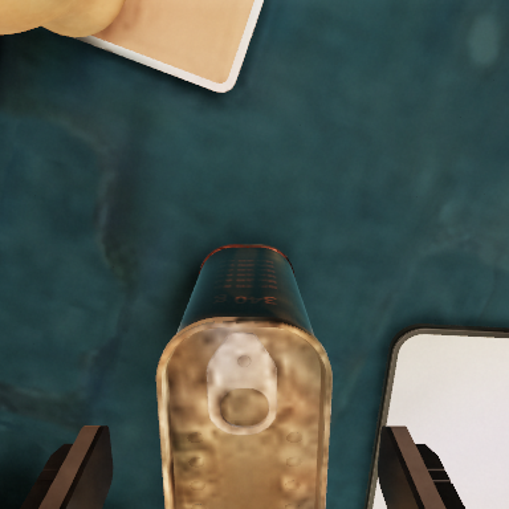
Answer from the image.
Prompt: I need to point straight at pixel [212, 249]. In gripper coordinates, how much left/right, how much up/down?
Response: It's 0.016 m left and 0.042 m up.

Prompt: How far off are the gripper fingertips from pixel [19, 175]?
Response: The gap is 0.144 m.

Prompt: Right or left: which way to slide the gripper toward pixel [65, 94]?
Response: I'm going with left.

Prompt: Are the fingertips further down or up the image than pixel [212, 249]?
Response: The fingertips are further down in the image.

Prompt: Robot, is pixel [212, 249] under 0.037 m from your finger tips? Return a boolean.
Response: False

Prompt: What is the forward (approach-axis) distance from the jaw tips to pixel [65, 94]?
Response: It's 0.074 m.

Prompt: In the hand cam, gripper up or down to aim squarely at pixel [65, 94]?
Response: Looks like up.

